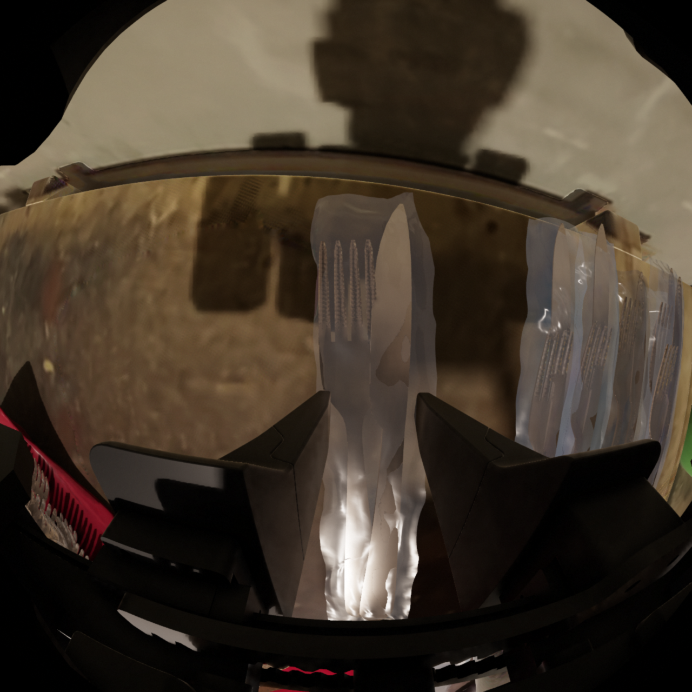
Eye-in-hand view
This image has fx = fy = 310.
Estimate the camera's range to the point at (499, 454). In inches, please. 2.4
Estimate the camera's range to the point at (309, 466). In inches, please. 2.9
Estimate the camera's range to the point at (636, 373). In inches, please. 5.6
